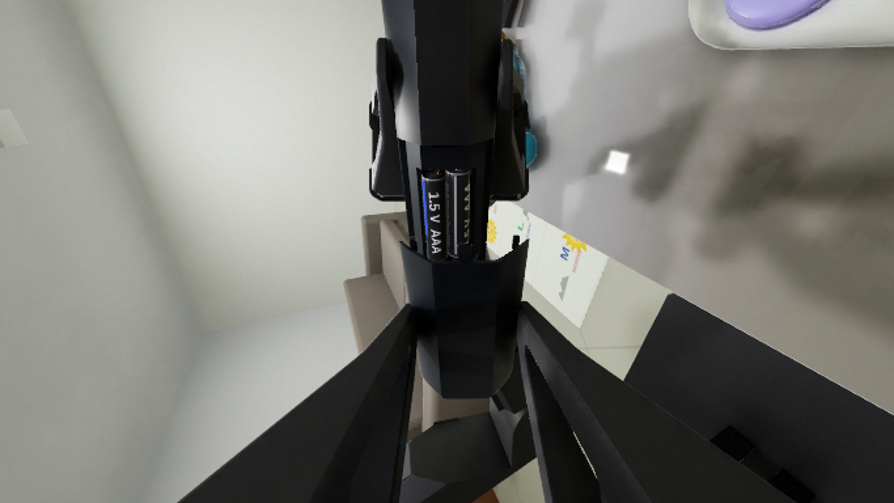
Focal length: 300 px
1. Does the TCP fall short of the black remote at column 457, row 0 after 2.1 centimetres along its heading?
yep
2. For a straight-on approach to the black remote at column 457, row 0, what lateral and vertical repositioning does the gripper need first?
left: 0.3 centimetres, up: 9.5 centimetres
